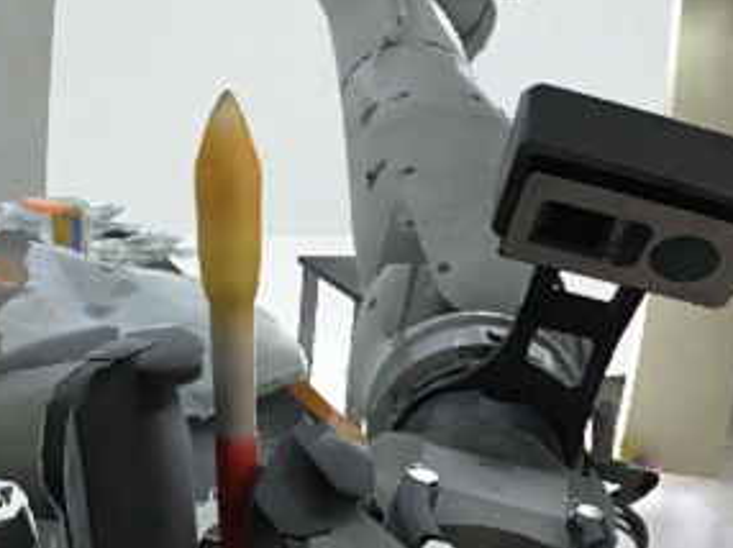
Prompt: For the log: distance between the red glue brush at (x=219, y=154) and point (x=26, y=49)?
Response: 76.0 inches

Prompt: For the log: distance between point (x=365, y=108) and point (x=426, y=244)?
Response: 4.3 inches

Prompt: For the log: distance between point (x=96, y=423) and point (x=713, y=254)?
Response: 6.0 inches

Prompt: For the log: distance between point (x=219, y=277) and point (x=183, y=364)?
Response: 0.9 inches

